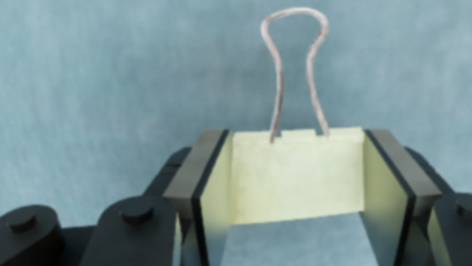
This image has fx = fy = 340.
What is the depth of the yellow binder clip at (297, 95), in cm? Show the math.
Real span ~ 5.1 cm
Endpoints: (297, 6), (297, 219)
Apparent span = 219 - 6 = 213 px
Distance from the camera = focal length * real span / apparent span = 340 * 5.1 / 213 = 8.1 cm
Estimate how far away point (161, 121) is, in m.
0.149
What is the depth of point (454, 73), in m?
0.142
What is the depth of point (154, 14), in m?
0.134
